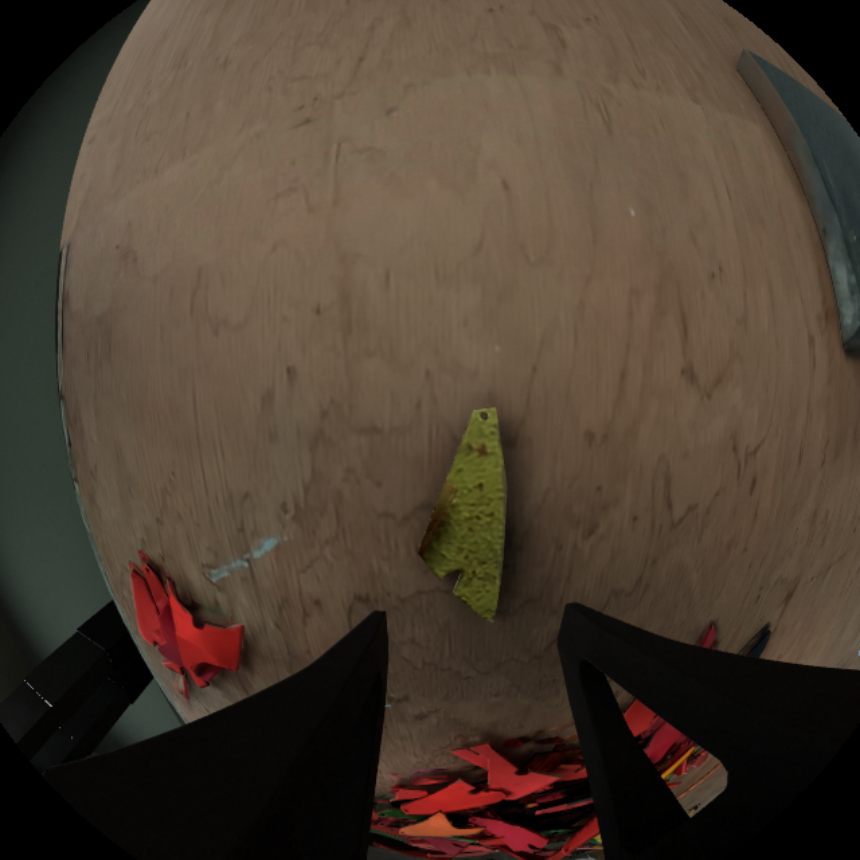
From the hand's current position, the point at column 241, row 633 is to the left.
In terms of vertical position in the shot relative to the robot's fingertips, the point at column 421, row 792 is further down.
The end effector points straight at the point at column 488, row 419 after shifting 1 centimetre to the right and 5 centimetres up.
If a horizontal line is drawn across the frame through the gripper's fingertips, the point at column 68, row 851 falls below it.
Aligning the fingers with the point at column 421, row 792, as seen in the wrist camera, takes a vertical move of 18 centimetres down.
